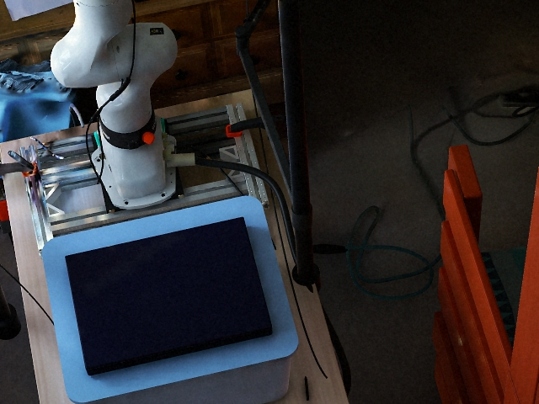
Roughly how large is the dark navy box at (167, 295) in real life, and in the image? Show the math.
Physical span ≈ 35.8 cm
Edges: (75, 316), (258, 275)
Apparent span = √((258 − 75)² + (316 − 275)²) = 188 px
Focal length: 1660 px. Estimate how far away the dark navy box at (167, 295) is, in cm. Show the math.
Distance from the camera = focal length × physical span / apparent span = 1660 × 35.8 / 188 = 316.1 cm
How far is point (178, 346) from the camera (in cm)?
312.7
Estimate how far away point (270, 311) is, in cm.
319.6
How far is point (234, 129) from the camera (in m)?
3.65
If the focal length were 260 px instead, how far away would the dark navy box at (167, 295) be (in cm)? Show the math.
Distance from the camera = focal length × physical span / apparent span = 260 × 35.8 / 188 = 49.5 cm
